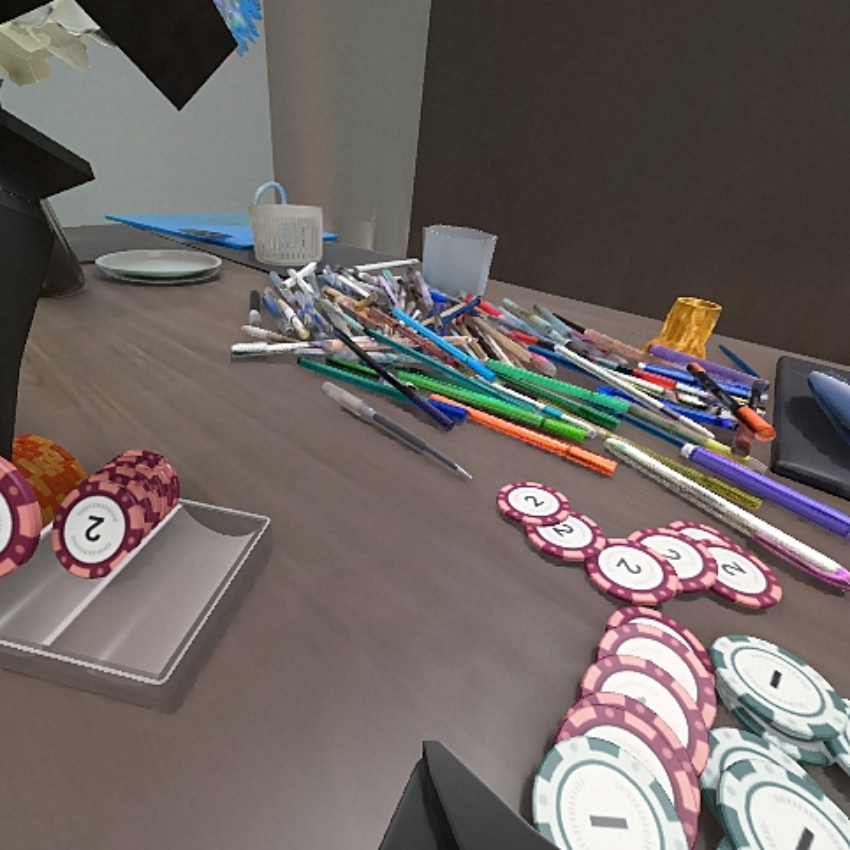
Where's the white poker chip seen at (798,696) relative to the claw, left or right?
right
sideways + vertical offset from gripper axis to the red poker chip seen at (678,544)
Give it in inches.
right: 5.3 in, up: 0.4 in
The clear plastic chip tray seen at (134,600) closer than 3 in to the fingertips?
nope
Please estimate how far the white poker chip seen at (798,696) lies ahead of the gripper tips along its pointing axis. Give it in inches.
3.4 in
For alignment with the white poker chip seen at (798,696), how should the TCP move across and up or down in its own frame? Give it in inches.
right: 5.4 in, down: 1.2 in
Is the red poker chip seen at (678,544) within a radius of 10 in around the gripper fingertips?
yep
